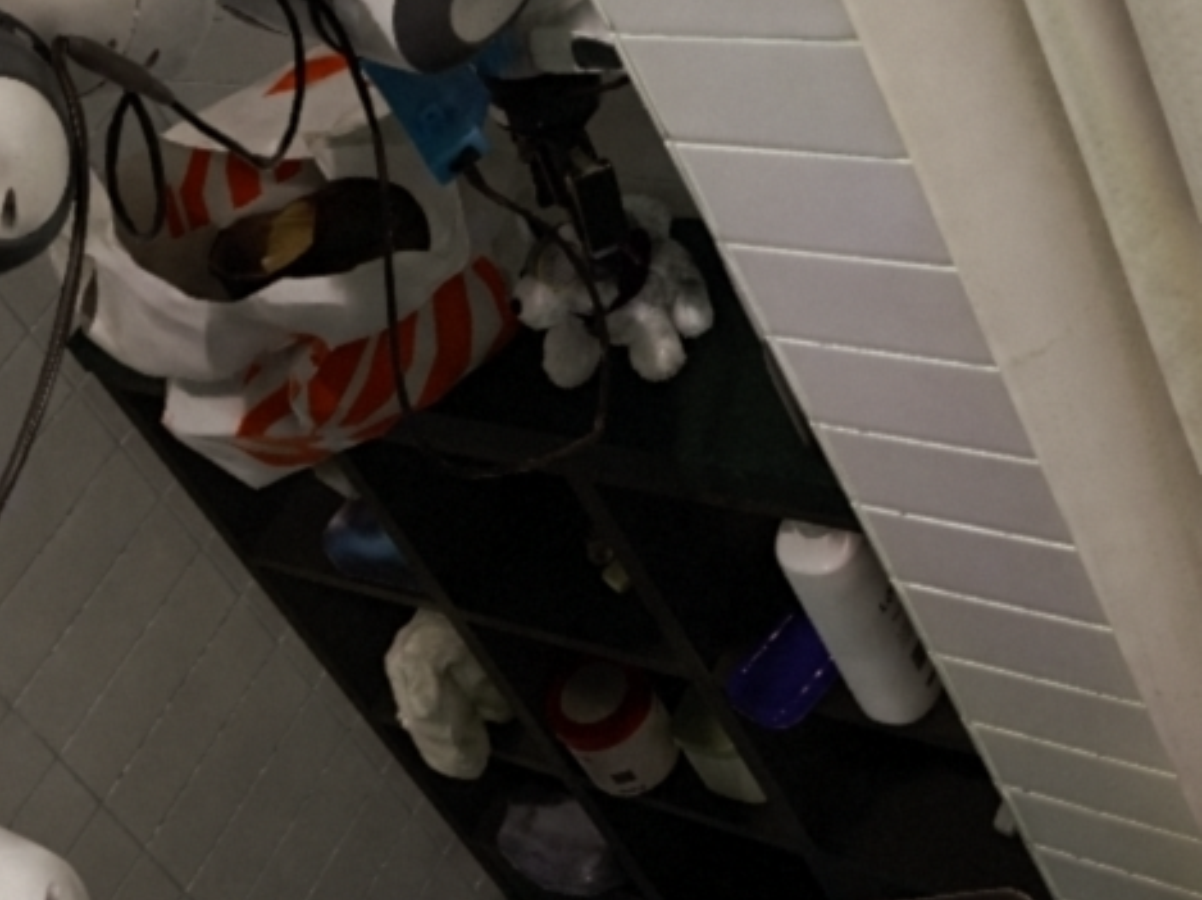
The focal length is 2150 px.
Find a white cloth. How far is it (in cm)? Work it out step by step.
Location: (460, 701)
Edges: (397, 635), (486, 760)
Size in pixels = √((486 - 397)² + (760 - 635)²) = 153 px
Real size ≈ 14.5 cm
Depth = focal length × real size / size in pixels = 2150 × 14.5 / 153 = 203.8 cm
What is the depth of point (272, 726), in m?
2.056
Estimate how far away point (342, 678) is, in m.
2.097
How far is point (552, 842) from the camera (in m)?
2.150
